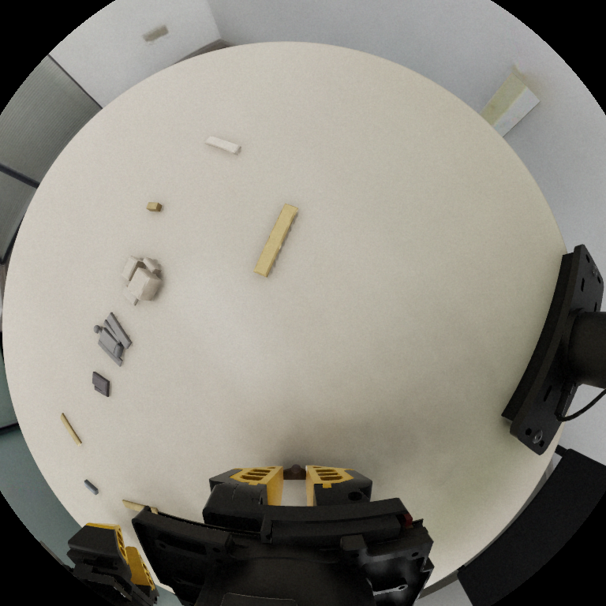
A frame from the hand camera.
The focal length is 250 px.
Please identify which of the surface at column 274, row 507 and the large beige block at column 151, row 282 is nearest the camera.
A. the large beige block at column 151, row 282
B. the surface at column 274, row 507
B
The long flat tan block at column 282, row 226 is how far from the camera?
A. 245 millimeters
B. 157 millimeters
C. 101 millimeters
B
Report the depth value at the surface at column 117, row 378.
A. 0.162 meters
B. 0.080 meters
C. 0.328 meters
A
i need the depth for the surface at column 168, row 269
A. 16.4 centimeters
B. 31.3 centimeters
A
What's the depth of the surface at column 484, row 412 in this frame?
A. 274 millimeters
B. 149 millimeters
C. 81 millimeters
B
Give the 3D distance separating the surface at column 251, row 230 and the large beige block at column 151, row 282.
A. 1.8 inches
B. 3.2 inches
B
